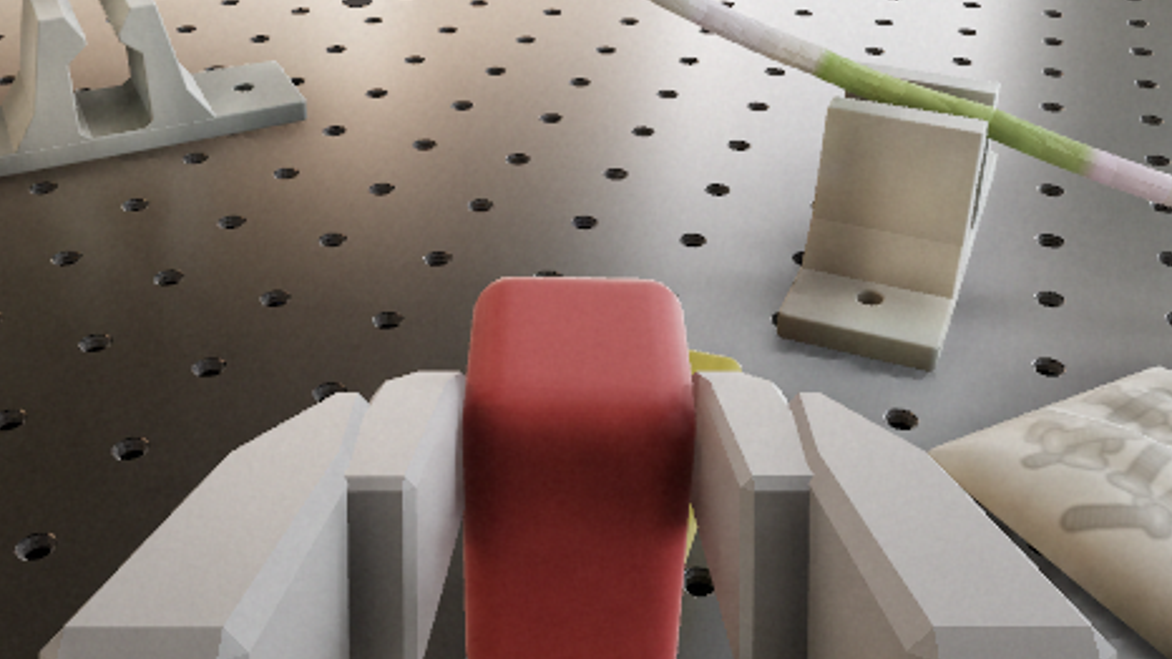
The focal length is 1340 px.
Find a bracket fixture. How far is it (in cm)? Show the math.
Position in the image: (926, 202)
Edge pixels: (859, 354), (918, 110)
Size in the image = sqrt((918 - 859)**2 + (354 - 110)**2) = 251 px
Real size ~ 5.0 cm
Distance = focal length * real size / size in the image = 1340 * 5.0 / 251 = 26.7 cm
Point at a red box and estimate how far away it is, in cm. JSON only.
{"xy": [536, 456], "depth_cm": 14.3}
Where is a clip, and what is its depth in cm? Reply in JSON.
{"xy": [44, 109], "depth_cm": 32.0}
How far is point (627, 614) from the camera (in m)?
0.15
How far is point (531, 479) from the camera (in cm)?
14.5
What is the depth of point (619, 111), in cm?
35.9
